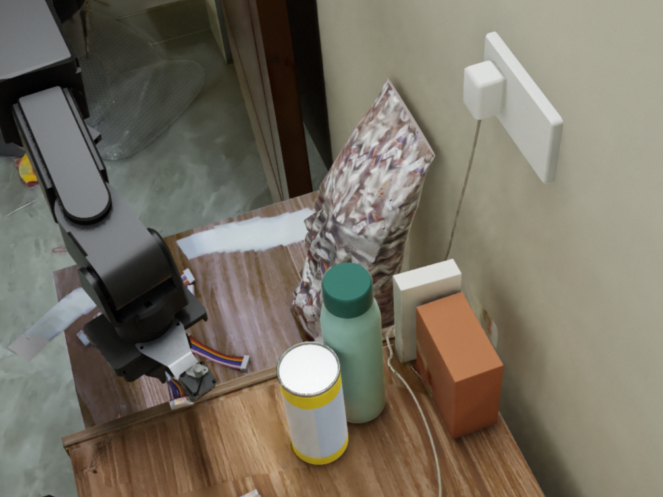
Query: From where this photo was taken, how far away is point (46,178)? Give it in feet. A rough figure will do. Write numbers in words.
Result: three feet
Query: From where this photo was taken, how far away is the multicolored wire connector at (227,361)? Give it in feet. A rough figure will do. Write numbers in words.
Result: four feet
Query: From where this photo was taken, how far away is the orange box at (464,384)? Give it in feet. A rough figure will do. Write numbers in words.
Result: three feet
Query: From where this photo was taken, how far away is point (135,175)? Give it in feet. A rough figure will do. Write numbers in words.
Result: eight feet
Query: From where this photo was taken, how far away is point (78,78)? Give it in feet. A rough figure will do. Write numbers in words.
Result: three feet
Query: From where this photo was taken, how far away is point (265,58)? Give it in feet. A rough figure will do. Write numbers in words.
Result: five feet
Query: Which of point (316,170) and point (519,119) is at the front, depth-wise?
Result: point (519,119)
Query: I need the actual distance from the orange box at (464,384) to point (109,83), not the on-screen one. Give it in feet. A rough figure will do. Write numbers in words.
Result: six feet
